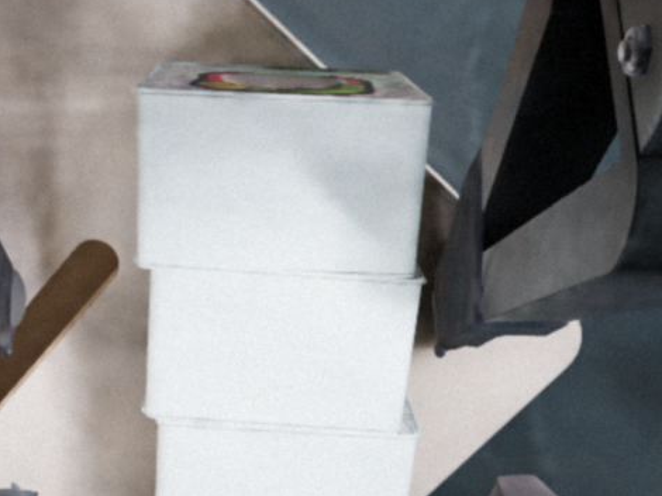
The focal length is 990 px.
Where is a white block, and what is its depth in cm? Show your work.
Position in the image: (341, 169)
Opposite edges: (136, 164), (425, 174)
Apparent size = √((425 - 136)² + (174 - 164)²) = 289 px
Real size ≈ 3.5 cm
Depth = focal length · real size / apparent size = 990 · 3.5 / 289 = 12.0 cm
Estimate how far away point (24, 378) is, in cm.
17.6
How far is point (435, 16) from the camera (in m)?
0.25
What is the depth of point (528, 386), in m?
0.17
